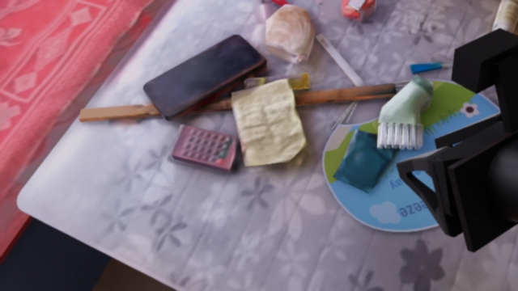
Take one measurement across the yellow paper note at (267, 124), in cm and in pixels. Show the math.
Actual span: about 8.0 cm
Edge pixels: (238, 132), (299, 116)
Span in the image = sqrt((299 - 238)^2 + (132 - 116)^2) = 63 px
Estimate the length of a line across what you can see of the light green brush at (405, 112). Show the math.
Actual span: about 4.7 cm
Edge pixels: (382, 108), (420, 116)
Span in the image = sqrt((420 - 382)^2 + (116 - 108)^2) = 39 px
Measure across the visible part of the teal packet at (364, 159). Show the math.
Actual span: about 5.7 cm
Edge pixels: (346, 151), (389, 171)
Span in the image = sqrt((389 - 346)^2 + (171 - 151)^2) = 47 px
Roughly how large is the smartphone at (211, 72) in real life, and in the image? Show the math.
Actual span: about 16.2 cm
Edge pixels: (153, 105), (255, 49)
Span in the image = sqrt((255 - 153)^2 + (105 - 49)^2) = 116 px
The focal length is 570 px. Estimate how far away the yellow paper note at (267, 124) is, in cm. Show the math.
Distance from the camera = focal length * actual span / span in the image = 570 * 8.0 / 63 = 72.4 cm
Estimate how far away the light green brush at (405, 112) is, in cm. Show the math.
Distance from the camera = focal length * actual span / span in the image = 570 * 4.7 / 39 = 68.7 cm
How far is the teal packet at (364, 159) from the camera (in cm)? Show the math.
Distance from the camera = focal length * actual span / span in the image = 570 * 5.7 / 47 = 69.1 cm
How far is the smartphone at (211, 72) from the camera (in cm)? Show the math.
Distance from the camera = focal length * actual span / span in the image = 570 * 16.2 / 116 = 79.6 cm
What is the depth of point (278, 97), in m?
0.736
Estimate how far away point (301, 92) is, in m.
0.751
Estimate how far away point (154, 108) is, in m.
0.772
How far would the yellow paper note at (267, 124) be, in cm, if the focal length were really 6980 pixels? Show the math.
Distance from the camera = focal length * actual span / span in the image = 6980 * 8.0 / 63 = 886.3 cm
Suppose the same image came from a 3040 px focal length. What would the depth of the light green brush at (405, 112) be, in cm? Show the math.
Distance from the camera = focal length * actual span / span in the image = 3040 * 4.7 / 39 = 366.4 cm
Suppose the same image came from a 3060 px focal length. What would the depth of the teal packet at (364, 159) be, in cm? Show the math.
Distance from the camera = focal length * actual span / span in the image = 3060 * 5.7 / 47 = 371.1 cm
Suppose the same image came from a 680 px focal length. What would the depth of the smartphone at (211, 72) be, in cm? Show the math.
Distance from the camera = focal length * actual span / span in the image = 680 * 16.2 / 116 = 95.0 cm
